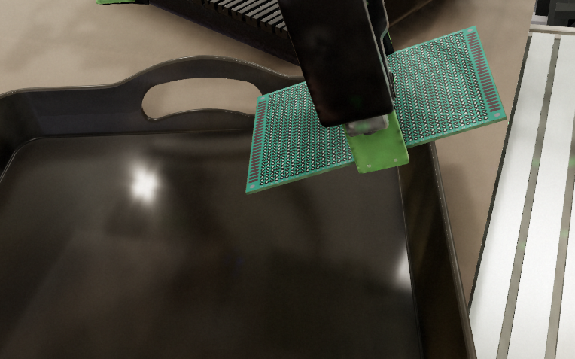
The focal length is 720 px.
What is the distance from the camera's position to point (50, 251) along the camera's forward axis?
1.300 ft

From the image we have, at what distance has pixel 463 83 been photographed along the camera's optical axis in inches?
13.03

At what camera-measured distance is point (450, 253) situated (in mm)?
334

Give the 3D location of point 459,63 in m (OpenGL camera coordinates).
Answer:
(0.082, 0.055, -0.344)

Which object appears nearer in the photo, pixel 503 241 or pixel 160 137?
pixel 160 137

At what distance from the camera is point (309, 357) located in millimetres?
329

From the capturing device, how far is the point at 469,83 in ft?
1.080

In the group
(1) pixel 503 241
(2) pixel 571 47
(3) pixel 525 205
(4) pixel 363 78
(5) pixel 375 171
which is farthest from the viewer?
(2) pixel 571 47

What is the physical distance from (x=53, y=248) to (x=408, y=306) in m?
0.195

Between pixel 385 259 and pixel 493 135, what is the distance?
0.430 ft

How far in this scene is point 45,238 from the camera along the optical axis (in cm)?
40.5

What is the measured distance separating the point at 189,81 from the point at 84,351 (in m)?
0.244

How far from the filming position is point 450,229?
34.6 cm

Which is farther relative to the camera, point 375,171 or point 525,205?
point 525,205

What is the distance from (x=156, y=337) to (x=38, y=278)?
81 mm

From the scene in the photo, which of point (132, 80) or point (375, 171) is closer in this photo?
point (375, 171)

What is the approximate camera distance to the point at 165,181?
1.430 feet

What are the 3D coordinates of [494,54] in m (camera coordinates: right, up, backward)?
(0.151, 0.091, -0.527)

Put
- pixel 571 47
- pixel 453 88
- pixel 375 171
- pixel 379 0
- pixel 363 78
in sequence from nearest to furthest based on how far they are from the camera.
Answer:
pixel 363 78 < pixel 379 0 < pixel 453 88 < pixel 375 171 < pixel 571 47

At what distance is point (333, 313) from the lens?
1.142 feet

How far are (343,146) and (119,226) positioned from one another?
0.488ft

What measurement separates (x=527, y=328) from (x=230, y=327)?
0.804 feet

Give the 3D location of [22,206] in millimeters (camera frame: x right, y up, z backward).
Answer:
(-157, -16, -428)
